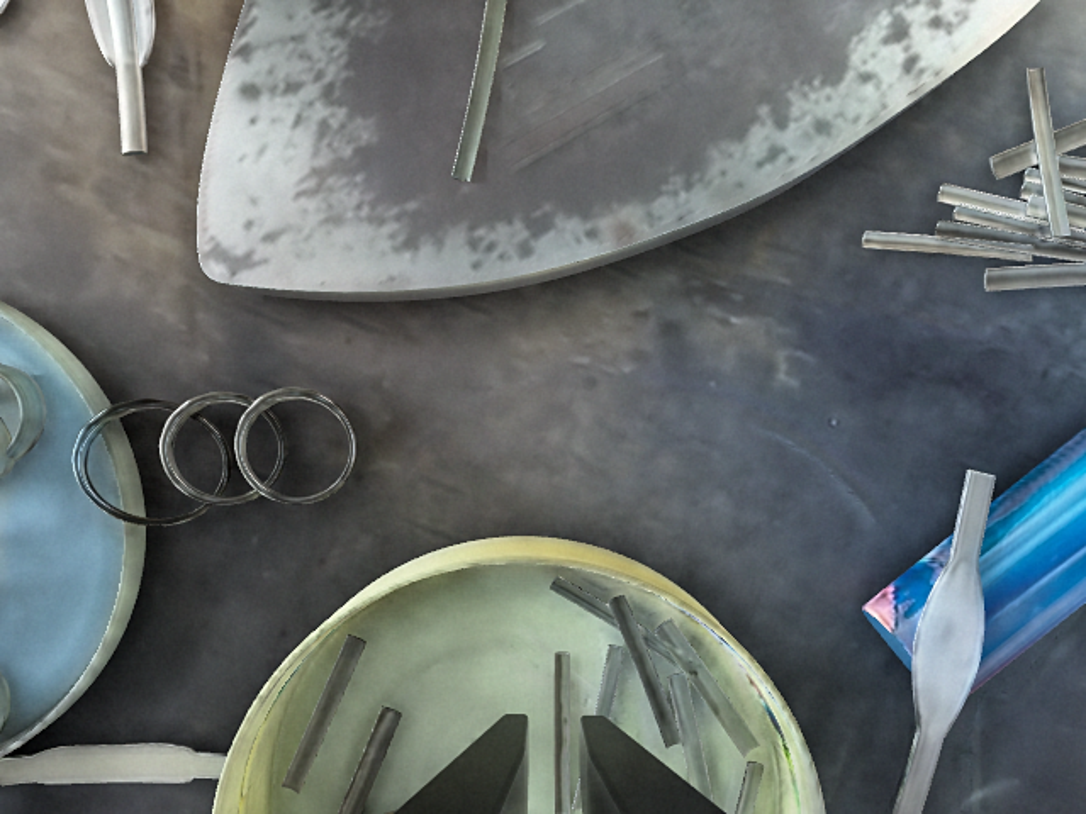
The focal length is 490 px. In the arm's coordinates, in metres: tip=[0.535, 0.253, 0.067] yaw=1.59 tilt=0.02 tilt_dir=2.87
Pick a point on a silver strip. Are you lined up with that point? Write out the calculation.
Silver strip: at (560, 687)
Where the gripper would land: (551, 674)
Gap right in the image ≈ 0.002 m
Gap up in the image ≈ -0.002 m
Image right, in the arm's axes = (cos(yaw), sin(yaw)) = (cos(1.59), sin(1.59)) = (-0.019, 1.000)
Image up, in the arm's axes = (-sin(yaw), cos(yaw)) = (-1.000, -0.019)
Move = gap right · image right + gap up · image up = 0.002 · (-0.019, 1.000) + (-0.002) · (-1.000, -0.019) = (0.002, 0.002) m
Goal = tip + move = (0.535, 0.253) + (0.002, 0.002) = (0.537, 0.255) m
Distance to move = √(0.002² + 0.002²) = 0.003 m
Lined up (within 0.02 m)? 0.003 < 0.02, so yes
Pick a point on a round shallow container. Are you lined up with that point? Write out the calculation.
Round shallow container: at (494, 652)
Where the gripper would land: (551, 674)
Gap right in the image ≈ -0.011 m
Gap up in the image ≈ 0.004 m
Image right, in the arm's axes = (cos(yaw), sin(yaw)) = (cos(1.59), sin(1.59)) = (-0.019, 1.000)
Image up, in the arm's axes = (-sin(yaw), cos(yaw)) = (-1.000, -0.019)
Move = gap right · image right + gap up · image up = -0.011 · (-0.019, 1.000) + 0.004 · (-1.000, -0.019) = (-0.004, -0.011) m
Goal = tip + move = (0.535, 0.253) + (-0.004, -0.011) = (0.531, 0.242) m
Distance to move = √((-0.004)² + (-0.011)²) = 0.012 m
Lined up (within 0.02 m)? 0.012 < 0.02, so yes
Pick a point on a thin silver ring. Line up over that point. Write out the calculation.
Thin silver ring: at (82, 446)
Where the gripper would land: (551, 674)
Gap right in the image ≈ -0.086 m
Gap up in the image ≈ 0.046 m
Image right, in the arm's axes = (cos(yaw), sin(yaw)) = (cos(1.59), sin(1.59)) = (-0.019, 1.000)
Image up, in the arm's axes = (-sin(yaw), cos(yaw)) = (-1.000, -0.019)
Move = gap right · image right + gap up · image up = -0.086 · (-0.019, 1.000) + 0.046 · (-1.000, -0.019) = (-0.044, -0.087) m
Goal = tip + move = (0.535, 0.253) + (-0.044, -0.087) = (0.491, 0.166) m
Distance to move = √((-0.044)² + (-0.087)²) = 0.097 m
Lined up before moving (within 0.02 m)? 0.097 ≥ 0.02, so no
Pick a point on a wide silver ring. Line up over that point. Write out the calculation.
Wide silver ring: at (31, 418)
Where the gripper would land: (551, 674)
Gap right in the image ≈ -0.097 m
Gap up in the image ≈ 0.051 m
Image right, in the arm's axes = (cos(yaw), sin(yaw)) = (cos(1.59), sin(1.59)) = (-0.019, 1.000)
Image up, in the arm's axes = (-sin(yaw), cos(yaw)) = (-1.000, -0.019)
Move = gap right · image right + gap up · image up = -0.097 · (-0.019, 1.000) + 0.051 · (-1.000, -0.019) = (-0.049, -0.098) m
Goal = tip + move = (0.535, 0.253) + (-0.049, -0.098) = (0.486, 0.155) m
Distance to move = √((-0.049)² + (-0.098)²) = 0.110 m
Lined up before moving (within 0.02 m)? 0.110 ≥ 0.02, so no
